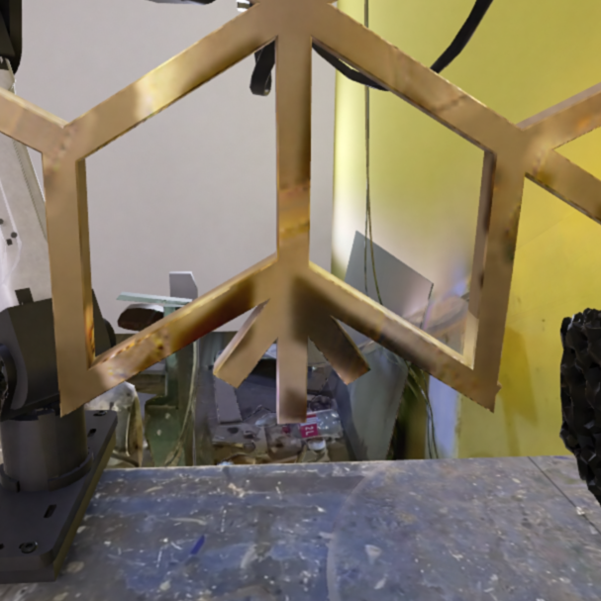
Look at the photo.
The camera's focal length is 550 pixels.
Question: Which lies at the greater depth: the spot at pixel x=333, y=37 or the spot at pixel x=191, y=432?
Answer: the spot at pixel x=191, y=432

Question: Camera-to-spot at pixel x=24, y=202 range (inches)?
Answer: 15.4 inches

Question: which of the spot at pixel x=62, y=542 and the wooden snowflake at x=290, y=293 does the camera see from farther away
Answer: the spot at pixel x=62, y=542

